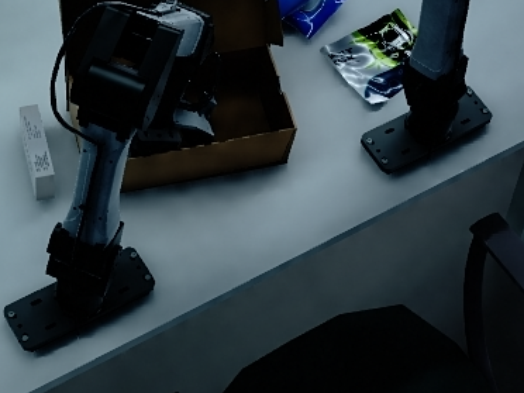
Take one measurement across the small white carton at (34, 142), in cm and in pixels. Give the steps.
Real size ≈ 13.3 cm
Edges: (26, 105), (47, 198)
Apparent size = √((47 − 26)² + (198 − 105)²) = 95 px
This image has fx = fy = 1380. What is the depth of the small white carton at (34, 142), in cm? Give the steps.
Depth = focal length × real size / apparent size = 1380 × 13.3 / 95 = 193.2 cm
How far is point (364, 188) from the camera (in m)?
1.981
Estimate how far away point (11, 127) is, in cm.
198.4
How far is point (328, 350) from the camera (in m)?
2.218
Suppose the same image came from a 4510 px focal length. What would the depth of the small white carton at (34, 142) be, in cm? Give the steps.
Depth = focal length × real size / apparent size = 4510 × 13.3 / 95 = 631.4 cm
